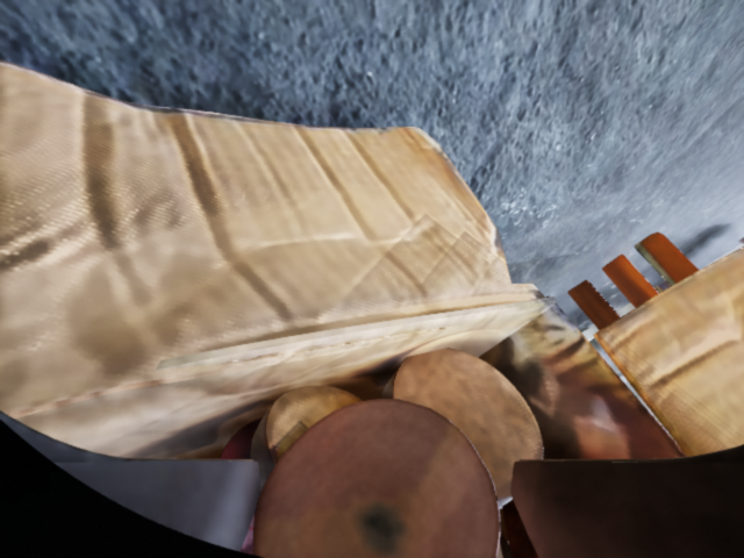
Determine the lateral and vertical displacement of the end effector required to align it with the spot at pixel column 288, row 228 in the gripper frame. Use m. No need to be exact.
Correction is 0.04 meters to the left and 0.06 meters up.
You're looking through the wrist camera. How would you move to aim straight at the spot at pixel column 290, row 194? Use m. No need to be exact.
Jog 0.04 meters to the left and 0.07 meters up.
Work out how far left or right the spot at pixel column 727, row 398 is from the claw. Use m. No need to be exact.
Roughly 0.17 meters to the right for the spot at pixel column 727, row 398.
How far away along the pointing direction is the spot at pixel column 290, row 194 from the gripper fingertips? Use m. No need to be exact.
0.10 meters ahead.
how far do I still have to push forward to be even with the spot at pixel column 727, row 398
Use m. No need to be exact.
The spot at pixel column 727, row 398 is 0.07 meters ahead.
What is the forward (approach-axis) distance from the jaw tips to the spot at pixel column 288, row 228? Use m. No need to be exact.
Roughly 0.07 meters.
